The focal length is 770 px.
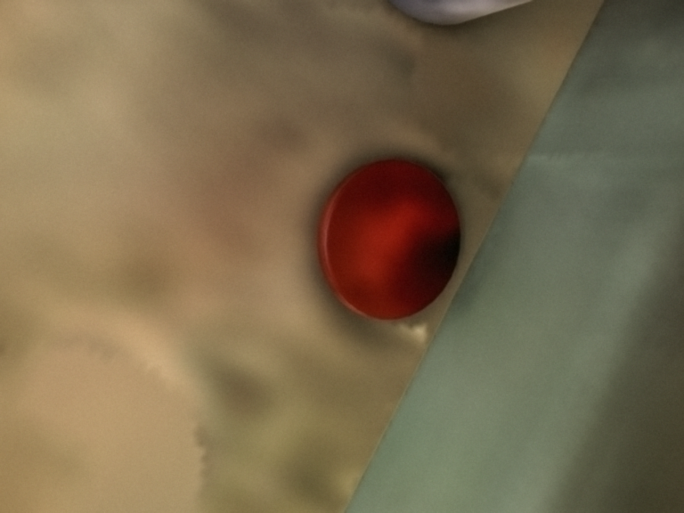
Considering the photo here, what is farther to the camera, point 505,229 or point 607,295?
point 505,229

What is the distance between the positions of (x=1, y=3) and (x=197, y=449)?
0.19 metres

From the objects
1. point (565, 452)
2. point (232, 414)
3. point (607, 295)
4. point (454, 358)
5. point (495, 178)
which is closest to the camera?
point (565, 452)

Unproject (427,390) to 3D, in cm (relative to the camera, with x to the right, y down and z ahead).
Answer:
(4.0, 6.2, 35.9)

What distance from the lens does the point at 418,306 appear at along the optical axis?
1.175 feet

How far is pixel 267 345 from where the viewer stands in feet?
1.10

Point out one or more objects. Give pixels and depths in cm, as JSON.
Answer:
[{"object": "red lid", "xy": [382, 208], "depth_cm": 34.5}]

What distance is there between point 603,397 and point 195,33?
8.27 inches

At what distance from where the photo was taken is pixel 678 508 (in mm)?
234

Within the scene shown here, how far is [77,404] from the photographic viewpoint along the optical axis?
30.1 centimetres

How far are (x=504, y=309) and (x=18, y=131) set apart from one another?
0.21m

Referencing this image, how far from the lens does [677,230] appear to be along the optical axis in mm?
289

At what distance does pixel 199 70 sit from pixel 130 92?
0.03 m

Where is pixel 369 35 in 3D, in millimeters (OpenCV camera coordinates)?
(12, -99, 345)

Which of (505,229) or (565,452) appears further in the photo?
(505,229)

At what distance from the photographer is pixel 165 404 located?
31.7cm

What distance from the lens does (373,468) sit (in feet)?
1.18

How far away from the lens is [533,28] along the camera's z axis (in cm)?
38.6
